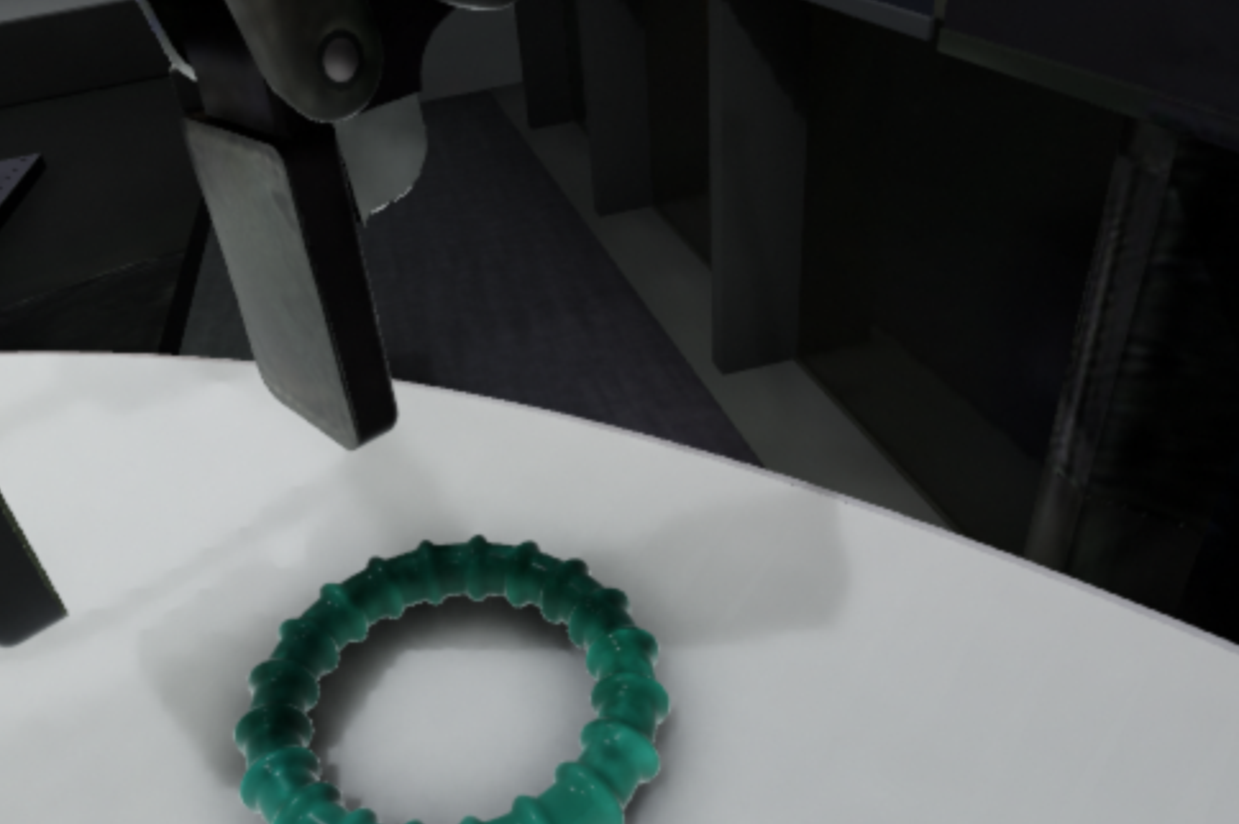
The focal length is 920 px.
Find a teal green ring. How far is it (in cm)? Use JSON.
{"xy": [584, 786], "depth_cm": 11.6}
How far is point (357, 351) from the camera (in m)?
0.102
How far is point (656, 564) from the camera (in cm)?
16.3
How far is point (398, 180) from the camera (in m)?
0.101
